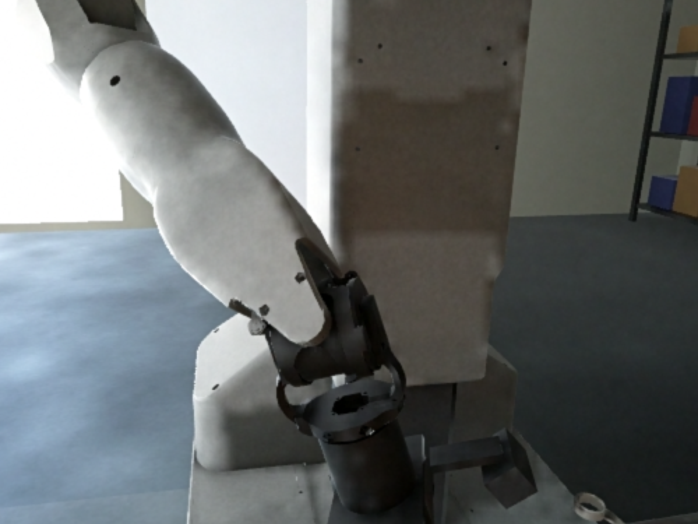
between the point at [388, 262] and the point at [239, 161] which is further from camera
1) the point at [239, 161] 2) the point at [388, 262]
2
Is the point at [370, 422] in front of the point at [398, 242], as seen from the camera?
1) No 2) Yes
2
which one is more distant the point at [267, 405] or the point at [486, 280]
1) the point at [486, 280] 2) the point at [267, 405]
2
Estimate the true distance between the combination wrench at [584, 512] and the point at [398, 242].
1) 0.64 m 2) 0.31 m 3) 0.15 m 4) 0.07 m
2
